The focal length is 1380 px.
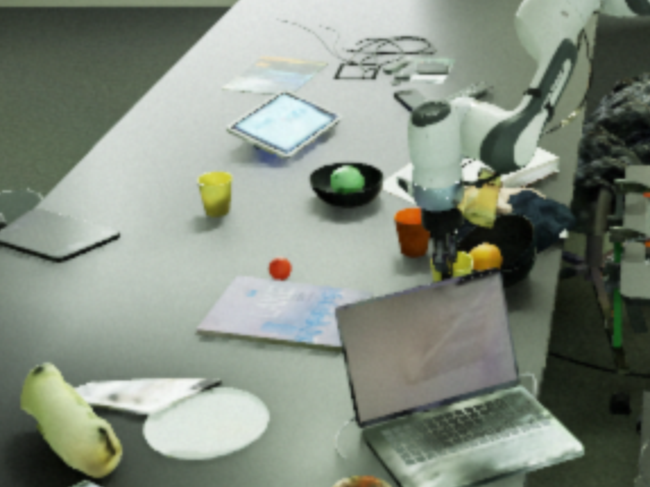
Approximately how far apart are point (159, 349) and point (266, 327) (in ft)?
0.670

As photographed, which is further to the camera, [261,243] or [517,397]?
[261,243]

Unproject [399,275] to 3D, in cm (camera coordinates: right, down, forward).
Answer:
(15.1, 6.4, 277.9)

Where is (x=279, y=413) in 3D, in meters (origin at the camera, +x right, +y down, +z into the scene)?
(-0.078, 0.292, 2.370)

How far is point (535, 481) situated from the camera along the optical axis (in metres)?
3.332

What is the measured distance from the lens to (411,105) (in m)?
3.540

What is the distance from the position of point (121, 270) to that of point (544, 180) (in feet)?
3.224

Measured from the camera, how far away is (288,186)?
10.462ft

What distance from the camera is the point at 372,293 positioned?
2.693 meters

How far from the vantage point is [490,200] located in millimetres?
2339

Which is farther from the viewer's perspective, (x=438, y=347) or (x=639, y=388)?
(x=639, y=388)

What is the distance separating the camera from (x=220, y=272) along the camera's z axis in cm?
283.6

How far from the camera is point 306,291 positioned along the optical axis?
271.8cm

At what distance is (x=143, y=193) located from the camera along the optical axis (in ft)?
10.519

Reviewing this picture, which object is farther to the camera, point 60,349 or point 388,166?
point 388,166

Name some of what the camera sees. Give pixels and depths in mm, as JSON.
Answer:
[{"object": "open laptop", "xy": [433, 349], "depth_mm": 2330}, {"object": "white plate", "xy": [234, 413], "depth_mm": 2372}, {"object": "flat rectangular slab", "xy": [35, 241], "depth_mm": 2993}]

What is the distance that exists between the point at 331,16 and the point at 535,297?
1853 mm

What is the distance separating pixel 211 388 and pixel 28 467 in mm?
354
